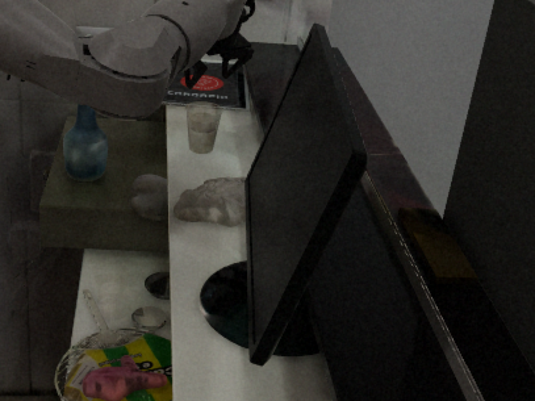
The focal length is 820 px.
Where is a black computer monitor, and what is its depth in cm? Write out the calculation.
Pixel: (259, 308)
Edge pixels: (249, 360), (331, 47)
Size in the image = sqrt((331 - 249)^2 + (360 - 47)^2) = 324 px
Real size: about 42.4 cm
Depth = focal length * real size / size in the image = 820 * 42.4 / 324 = 107.3 cm
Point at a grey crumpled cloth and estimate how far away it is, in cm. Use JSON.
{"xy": [230, 213], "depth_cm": 137.1}
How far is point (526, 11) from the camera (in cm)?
109.7
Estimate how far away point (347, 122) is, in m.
0.897
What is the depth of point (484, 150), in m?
1.210
